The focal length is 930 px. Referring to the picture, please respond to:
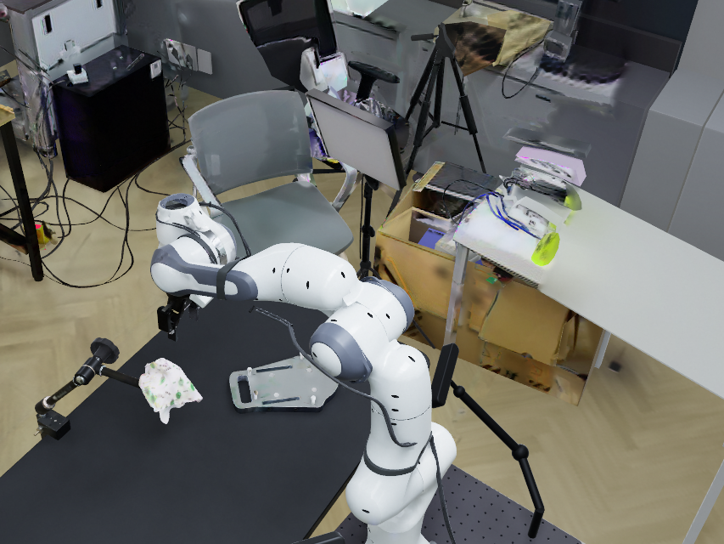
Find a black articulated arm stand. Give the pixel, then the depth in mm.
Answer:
[110,352], 2201 mm

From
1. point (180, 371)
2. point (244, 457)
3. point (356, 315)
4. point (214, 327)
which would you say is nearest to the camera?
point (356, 315)

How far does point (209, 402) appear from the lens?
2.391 meters

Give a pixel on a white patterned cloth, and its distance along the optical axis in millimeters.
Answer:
[170, 380], 2083 millimeters

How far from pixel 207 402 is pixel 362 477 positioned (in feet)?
2.556

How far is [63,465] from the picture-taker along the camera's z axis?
2.218 metres

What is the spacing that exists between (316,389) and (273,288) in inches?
31.40

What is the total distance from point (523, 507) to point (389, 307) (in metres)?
0.819

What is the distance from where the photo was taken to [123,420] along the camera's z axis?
2.331m

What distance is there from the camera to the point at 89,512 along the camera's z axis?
6.969ft

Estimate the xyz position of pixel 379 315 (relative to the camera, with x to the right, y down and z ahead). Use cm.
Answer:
(3.1, 7.6, 161.9)

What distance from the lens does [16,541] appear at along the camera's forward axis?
2.058m

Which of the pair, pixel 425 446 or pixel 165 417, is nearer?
pixel 425 446

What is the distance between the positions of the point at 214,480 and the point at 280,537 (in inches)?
8.77

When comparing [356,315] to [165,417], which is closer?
[356,315]

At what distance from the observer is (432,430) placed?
5.958 feet

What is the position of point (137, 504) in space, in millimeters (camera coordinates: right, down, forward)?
(-516, 535, 2149)

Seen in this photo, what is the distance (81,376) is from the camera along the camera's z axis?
2120 millimetres

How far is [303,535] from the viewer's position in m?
2.115
